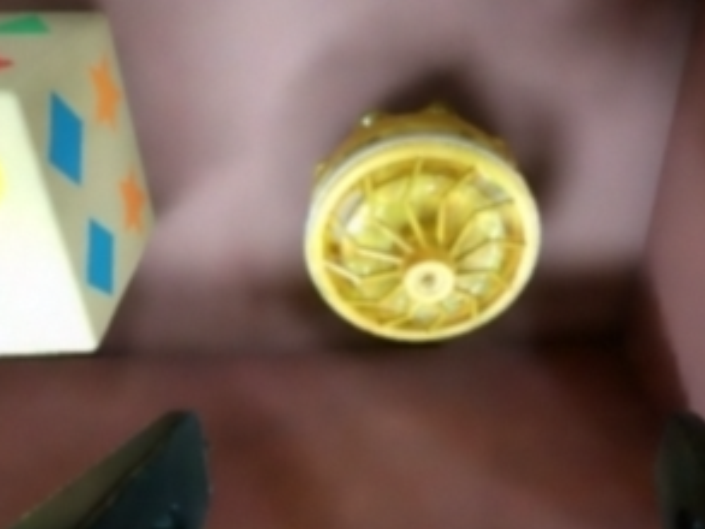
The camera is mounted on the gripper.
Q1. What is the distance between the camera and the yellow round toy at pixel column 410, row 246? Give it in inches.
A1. approx. 5.9 inches

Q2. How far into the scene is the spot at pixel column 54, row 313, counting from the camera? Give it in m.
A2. approx. 0.137 meters

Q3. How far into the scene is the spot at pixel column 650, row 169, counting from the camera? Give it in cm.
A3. approx. 17.4 centimeters

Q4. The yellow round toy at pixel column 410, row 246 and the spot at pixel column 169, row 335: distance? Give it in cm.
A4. approx. 8.3 centimeters

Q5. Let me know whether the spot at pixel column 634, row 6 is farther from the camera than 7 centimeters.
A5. yes

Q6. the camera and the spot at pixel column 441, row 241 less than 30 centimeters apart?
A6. yes

